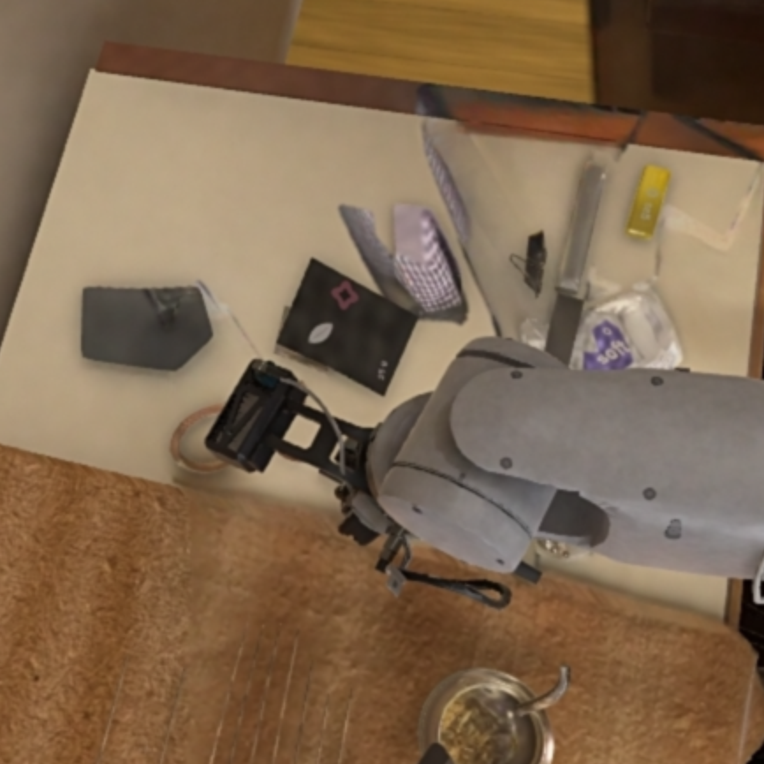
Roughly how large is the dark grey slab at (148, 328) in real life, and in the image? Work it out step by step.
True size ~ 10.8 cm
Endpoints: (80, 328), (210, 328)
Size in pixels = 210 - 80 = 130 px
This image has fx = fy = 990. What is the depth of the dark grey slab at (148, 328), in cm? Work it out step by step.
Depth = focal length * true size / size in pixels = 990 * 10.8 / 130 = 82.2 cm
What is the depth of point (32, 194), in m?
0.913
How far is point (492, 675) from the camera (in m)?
0.618
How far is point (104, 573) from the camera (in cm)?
74.5
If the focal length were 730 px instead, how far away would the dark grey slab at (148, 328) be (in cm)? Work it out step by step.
Depth = focal length * true size / size in pixels = 730 * 10.8 / 130 = 60.6 cm
